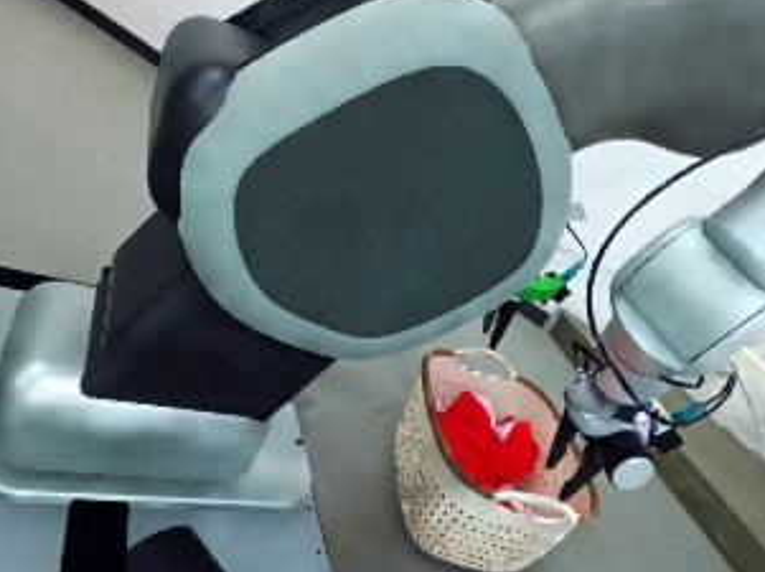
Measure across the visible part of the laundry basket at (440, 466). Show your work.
Physical span ≈ 29.0 cm
Edges: (421, 362), (533, 560)
Apparent span = √((533 − 421)² + (560 − 362)²) = 227 px
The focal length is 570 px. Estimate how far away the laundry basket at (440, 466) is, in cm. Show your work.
Distance = focal length × physical span ÷ apparent span = 570 × 29.0 ÷ 227 = 72.8 cm
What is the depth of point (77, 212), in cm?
98.9
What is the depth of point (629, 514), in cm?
101.4
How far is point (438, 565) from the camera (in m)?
0.720
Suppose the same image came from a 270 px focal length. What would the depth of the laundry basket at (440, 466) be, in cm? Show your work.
Distance = focal length × physical span ÷ apparent span = 270 × 29.0 ÷ 227 = 34.5 cm
